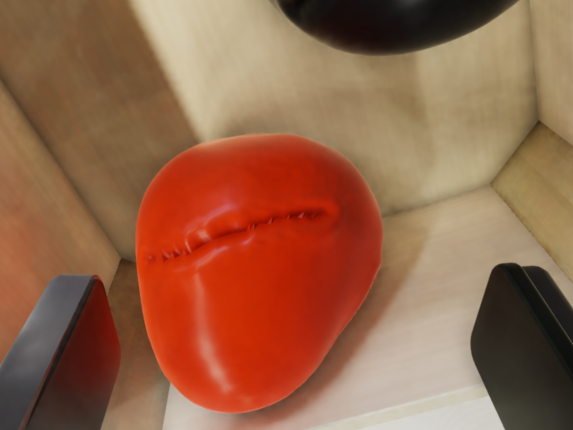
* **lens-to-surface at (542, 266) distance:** 11 centimetres
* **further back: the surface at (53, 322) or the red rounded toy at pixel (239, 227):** the red rounded toy at pixel (239, 227)
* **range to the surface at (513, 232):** 12 centimetres
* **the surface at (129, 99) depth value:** 12 centimetres
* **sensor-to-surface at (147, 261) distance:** 9 centimetres
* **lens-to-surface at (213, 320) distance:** 8 centimetres
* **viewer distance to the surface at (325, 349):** 10 centimetres
